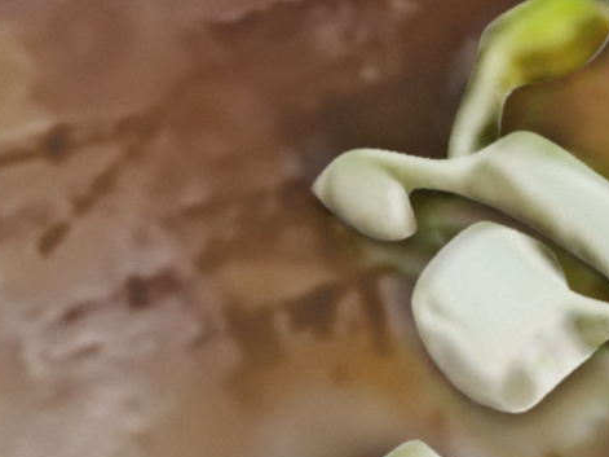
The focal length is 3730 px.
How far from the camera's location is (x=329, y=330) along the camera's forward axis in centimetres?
50.6

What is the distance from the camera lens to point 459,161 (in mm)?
516

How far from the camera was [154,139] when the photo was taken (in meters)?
0.529

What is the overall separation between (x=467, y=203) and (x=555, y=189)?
0.014 m

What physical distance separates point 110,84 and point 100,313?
4.1 cm

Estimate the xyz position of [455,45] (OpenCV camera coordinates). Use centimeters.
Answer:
(2.2, -2.6, 53.6)

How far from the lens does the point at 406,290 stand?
50.9cm

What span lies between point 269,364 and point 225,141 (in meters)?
0.040

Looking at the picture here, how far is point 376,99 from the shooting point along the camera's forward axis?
0.531 metres

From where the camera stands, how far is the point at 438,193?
51.9cm

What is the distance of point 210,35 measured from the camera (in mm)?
540

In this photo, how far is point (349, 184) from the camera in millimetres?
515

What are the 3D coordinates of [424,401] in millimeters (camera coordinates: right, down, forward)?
(16, 23, 497)

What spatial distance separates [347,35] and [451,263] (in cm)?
5.0

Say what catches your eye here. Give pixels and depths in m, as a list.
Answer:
- green stem scrap [587,18]: 0.534 m
